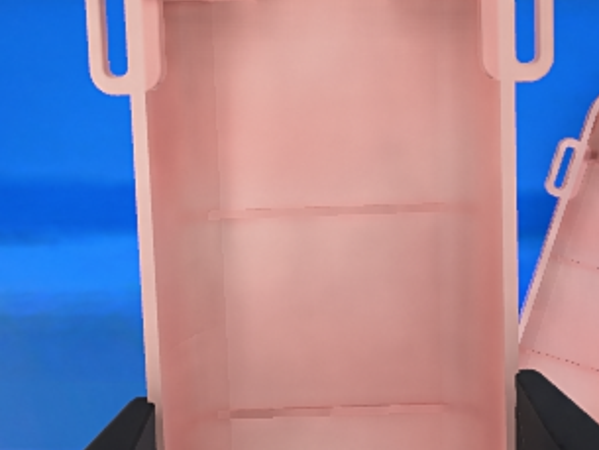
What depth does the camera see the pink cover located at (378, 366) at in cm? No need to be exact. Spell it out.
Twelve centimetres.

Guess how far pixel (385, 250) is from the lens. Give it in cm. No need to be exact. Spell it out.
Eleven centimetres.

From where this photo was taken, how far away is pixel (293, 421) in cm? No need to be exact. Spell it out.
Twelve centimetres.

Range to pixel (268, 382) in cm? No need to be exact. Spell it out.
Twelve centimetres.

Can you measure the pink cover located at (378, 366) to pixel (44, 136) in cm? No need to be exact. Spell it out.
Fourteen centimetres.

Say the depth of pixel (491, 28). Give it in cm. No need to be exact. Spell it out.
Ten centimetres.

